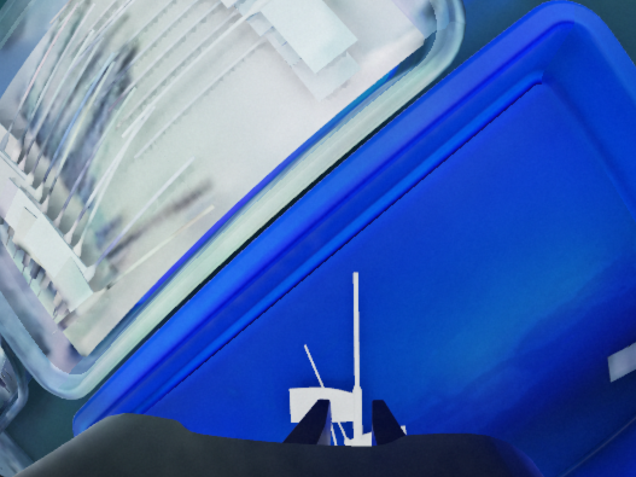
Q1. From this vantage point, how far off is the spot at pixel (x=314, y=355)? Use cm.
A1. about 17.8 cm

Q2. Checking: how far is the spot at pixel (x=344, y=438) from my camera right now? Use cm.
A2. about 18.5 cm

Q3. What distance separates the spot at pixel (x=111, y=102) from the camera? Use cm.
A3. about 12.2 cm

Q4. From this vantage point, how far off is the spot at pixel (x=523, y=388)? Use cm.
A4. about 17.0 cm

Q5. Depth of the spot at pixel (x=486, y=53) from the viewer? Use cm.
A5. about 11.9 cm

